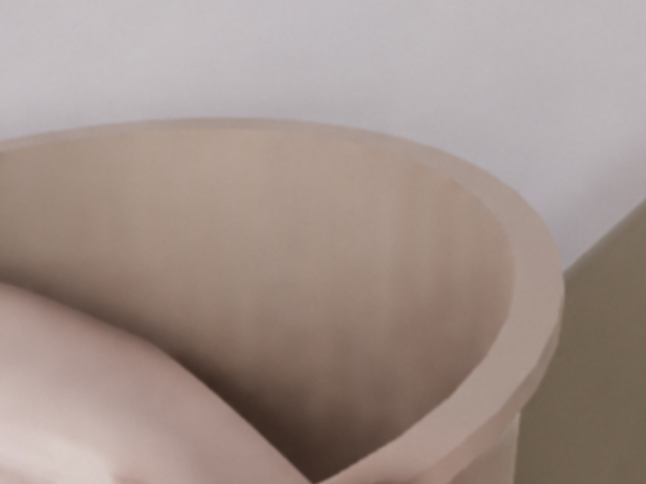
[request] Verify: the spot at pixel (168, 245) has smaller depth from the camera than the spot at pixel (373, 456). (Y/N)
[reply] N
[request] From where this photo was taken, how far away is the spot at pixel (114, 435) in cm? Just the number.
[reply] 18.7
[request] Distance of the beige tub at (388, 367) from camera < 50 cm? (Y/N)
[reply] Y
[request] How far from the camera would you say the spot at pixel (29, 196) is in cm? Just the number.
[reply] 25.1
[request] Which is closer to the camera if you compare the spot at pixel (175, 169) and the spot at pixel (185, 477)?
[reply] spot at pixel (185, 477)
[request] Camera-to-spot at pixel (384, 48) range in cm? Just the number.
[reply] 41.9
